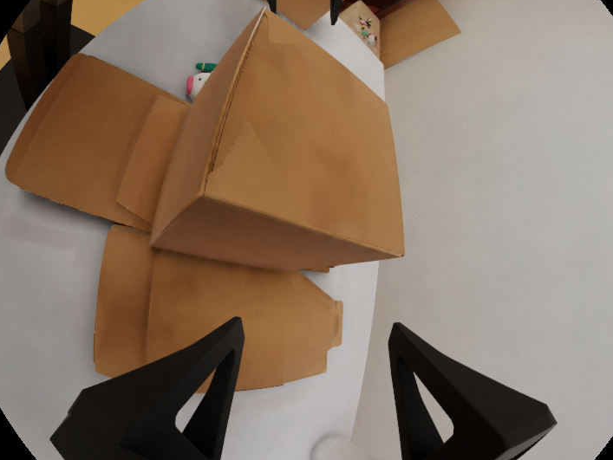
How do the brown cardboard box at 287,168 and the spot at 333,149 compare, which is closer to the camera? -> The brown cardboard box at 287,168.
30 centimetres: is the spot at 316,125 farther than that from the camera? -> No.
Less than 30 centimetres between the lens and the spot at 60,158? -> Yes.
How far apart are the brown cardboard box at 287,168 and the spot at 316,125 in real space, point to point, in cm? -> 4.2 centimetres.
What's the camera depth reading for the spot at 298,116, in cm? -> 13.1 centimetres.
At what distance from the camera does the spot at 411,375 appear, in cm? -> 8.4 centimetres.
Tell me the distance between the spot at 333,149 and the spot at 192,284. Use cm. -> 17.9 centimetres.
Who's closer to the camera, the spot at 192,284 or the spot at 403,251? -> The spot at 403,251.
